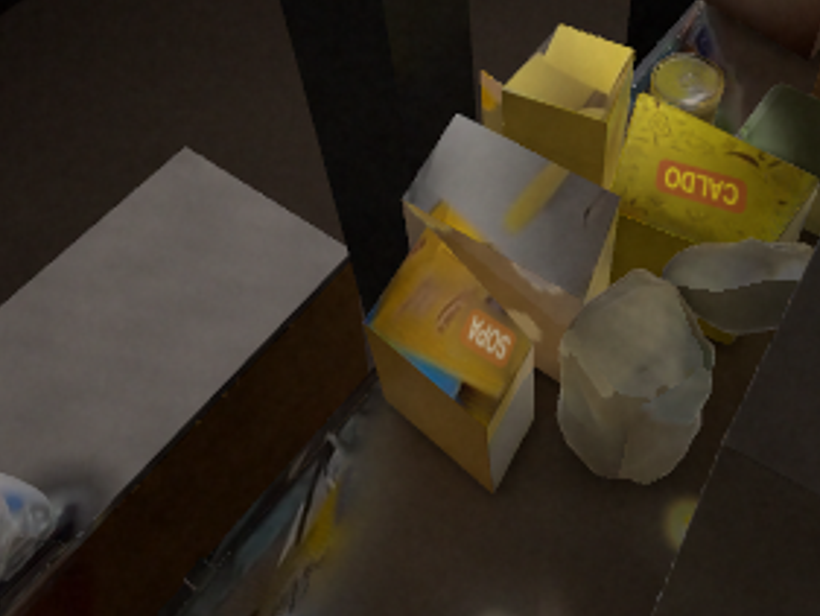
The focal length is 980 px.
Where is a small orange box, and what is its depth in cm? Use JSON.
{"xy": [471, 389], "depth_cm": 69.7}
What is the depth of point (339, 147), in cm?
118.1
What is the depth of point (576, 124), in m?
0.820
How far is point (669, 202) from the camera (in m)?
0.790
